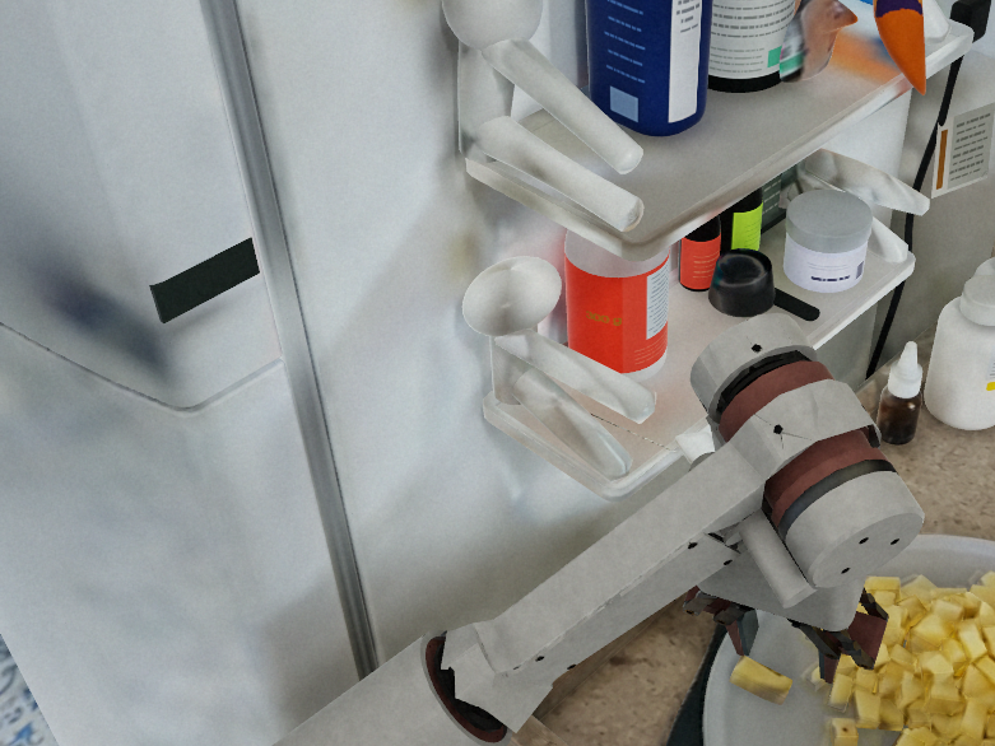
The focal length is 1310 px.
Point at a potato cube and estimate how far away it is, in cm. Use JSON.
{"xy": [759, 677], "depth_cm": 81.2}
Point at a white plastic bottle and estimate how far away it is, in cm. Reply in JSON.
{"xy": [962, 401], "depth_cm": 99.1}
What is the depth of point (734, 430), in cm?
46.4
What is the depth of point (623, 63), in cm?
66.1
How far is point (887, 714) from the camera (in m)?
0.80
